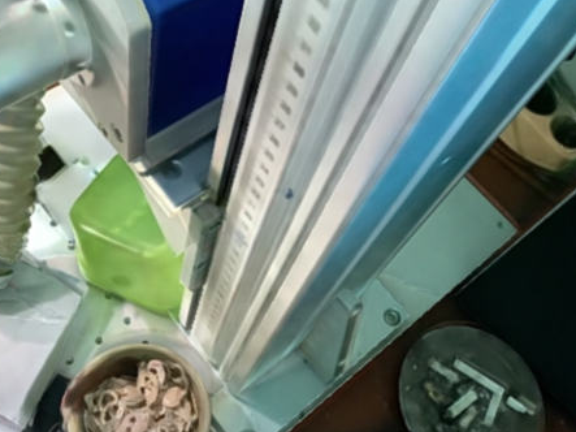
**Give me the range from the camera to point (103, 413). Round it.**
about 46 cm

**What's the front-to-back distance from point (297, 246) to point (3, 283), relative to the camera? Round it.**
about 16 cm

**How far is it from point (3, 283) over to point (320, 220)? Round it.**
about 29 cm

**Measure how far point (297, 246) and point (346, 276) are from each other. Round it.**
about 9 cm

**What's the length of the vector from point (103, 413) to point (81, 178)? Round it.**
about 20 cm

**i need the depth for point (346, 276)
Round it.**
about 38 cm

**how about point (320, 220), is it farther than 10 cm from the camera**
yes

